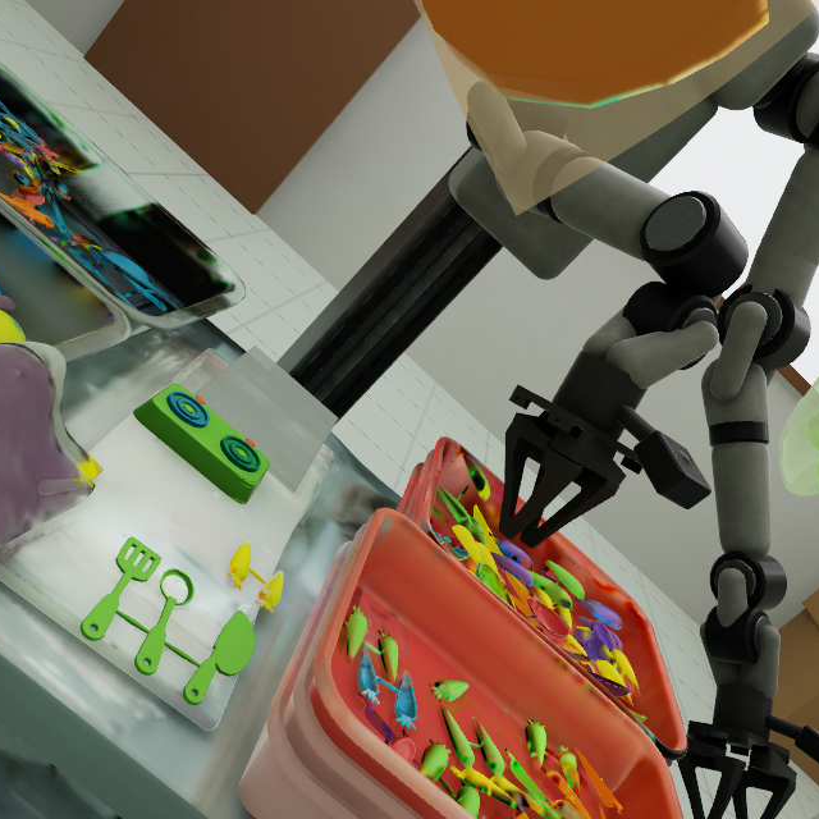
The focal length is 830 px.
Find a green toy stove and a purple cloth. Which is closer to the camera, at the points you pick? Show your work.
Green toy stove: pixel (230, 474), depth ≈ 52.7 cm
Purple cloth: pixel (10, 469), depth ≈ 36.9 cm
Comparison: 36.9 < 52.7
Closer: purple cloth
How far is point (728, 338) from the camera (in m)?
0.91
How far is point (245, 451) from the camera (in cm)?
55.3
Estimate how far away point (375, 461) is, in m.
2.29
